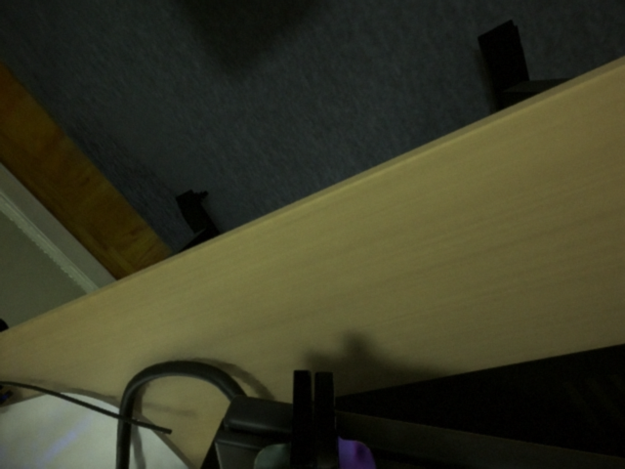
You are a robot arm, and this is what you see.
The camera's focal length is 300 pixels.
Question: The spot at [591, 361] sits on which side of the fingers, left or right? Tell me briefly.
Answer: Right.

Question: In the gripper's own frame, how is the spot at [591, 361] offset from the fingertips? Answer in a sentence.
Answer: Move the gripper 17.9 cm right, 3.6 cm down and 5.4 cm forward.

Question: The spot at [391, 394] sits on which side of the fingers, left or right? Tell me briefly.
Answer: Right.

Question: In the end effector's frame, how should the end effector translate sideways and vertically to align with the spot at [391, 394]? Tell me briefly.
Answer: It's 6.2 cm right and 9.5 cm down.

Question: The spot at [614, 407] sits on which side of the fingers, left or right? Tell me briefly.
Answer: Right.

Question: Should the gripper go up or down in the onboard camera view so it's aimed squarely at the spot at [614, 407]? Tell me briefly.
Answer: Head down to aim at the spot at [614, 407].

